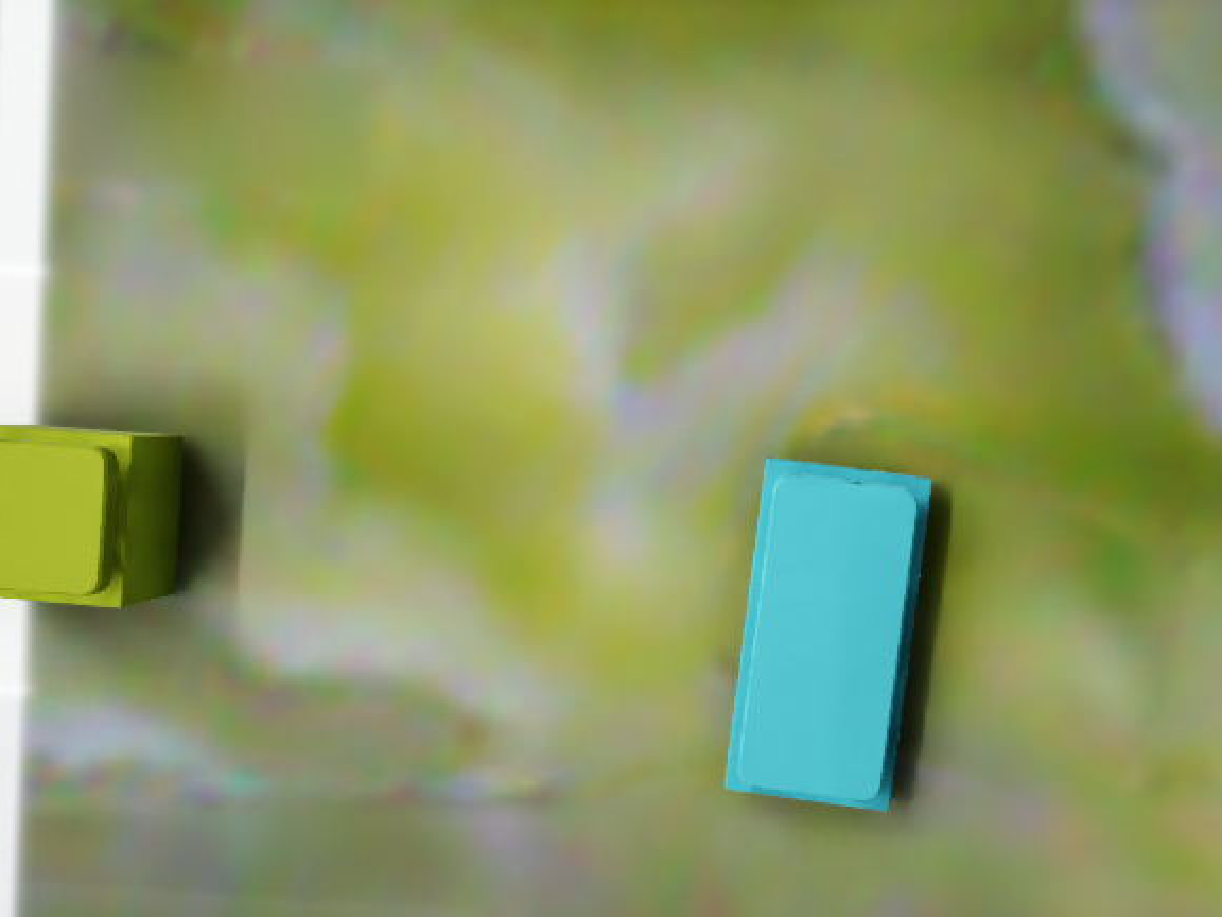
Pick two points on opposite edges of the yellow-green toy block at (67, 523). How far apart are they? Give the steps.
Physical span ≈ 1.6 cm
Edges: (63, 602), (74, 426)
Apparent span = sqrt((74 - 63)^2 + (602 - 426)^2) = 176 px
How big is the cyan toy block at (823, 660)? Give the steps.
Physical span ≈ 3.1 cm
Edges: (806, 799), (849, 467)
Apparent span = sqrt((849 - 806)^2 + (799 - 467)^2) = 335 px
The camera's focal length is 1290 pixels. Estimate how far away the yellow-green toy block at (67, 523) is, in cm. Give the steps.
Distance from the camera = focal length * physical span / apparent span = 1290 * 1.6 / 176 = 11.7 cm
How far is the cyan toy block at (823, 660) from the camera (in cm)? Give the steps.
Distance from the camera = focal length * physical span / apparent span = 1290 * 3.1 / 335 = 11.9 cm
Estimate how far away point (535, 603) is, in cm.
12.6
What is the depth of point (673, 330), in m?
0.125
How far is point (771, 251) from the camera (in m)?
0.125
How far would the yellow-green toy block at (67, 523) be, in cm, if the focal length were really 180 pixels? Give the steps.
Distance from the camera = focal length * physical span / apparent span = 180 * 1.6 / 176 = 1.6 cm
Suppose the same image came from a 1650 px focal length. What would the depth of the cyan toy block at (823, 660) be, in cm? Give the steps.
Distance from the camera = focal length * physical span / apparent span = 1650 * 3.1 / 335 = 15.3 cm
